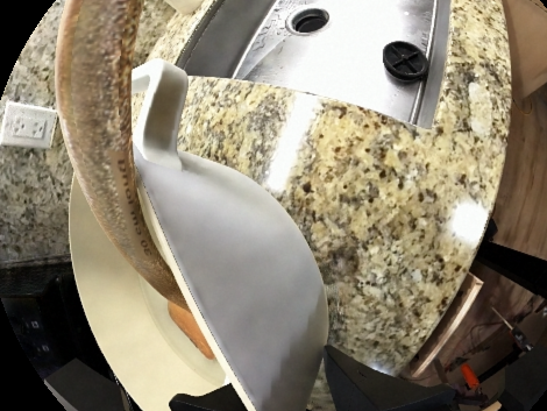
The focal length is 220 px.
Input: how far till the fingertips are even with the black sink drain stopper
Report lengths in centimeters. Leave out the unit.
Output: 17.8
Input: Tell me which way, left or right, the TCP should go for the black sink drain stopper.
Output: right
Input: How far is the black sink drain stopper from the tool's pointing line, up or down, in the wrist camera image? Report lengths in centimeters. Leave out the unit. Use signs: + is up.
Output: 33.1
